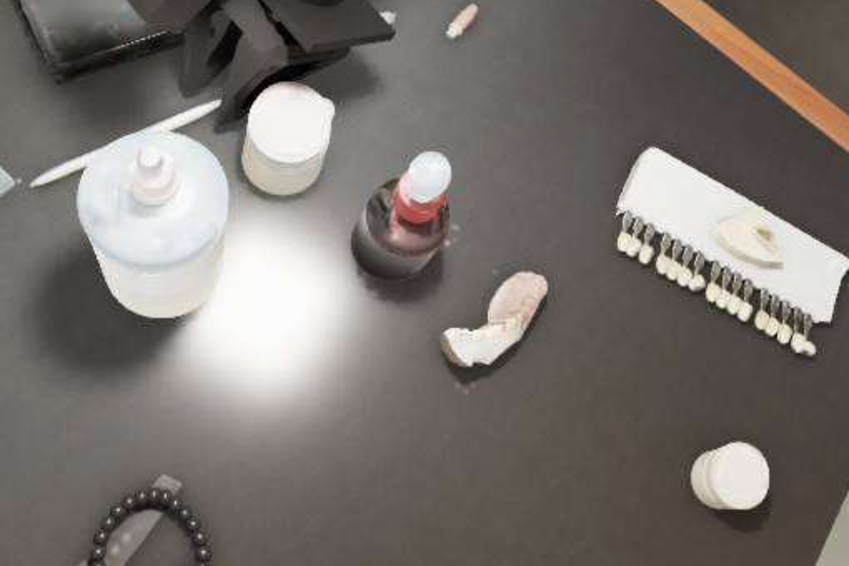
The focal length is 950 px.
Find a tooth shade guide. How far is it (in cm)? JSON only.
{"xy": [691, 193], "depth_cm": 59.6}
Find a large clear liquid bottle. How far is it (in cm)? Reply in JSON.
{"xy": [130, 235], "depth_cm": 38.4}
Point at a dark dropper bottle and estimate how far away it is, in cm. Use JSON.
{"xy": [382, 250], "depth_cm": 48.2}
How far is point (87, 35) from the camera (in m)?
0.520
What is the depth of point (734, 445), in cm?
52.9
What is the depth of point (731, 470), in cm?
52.3
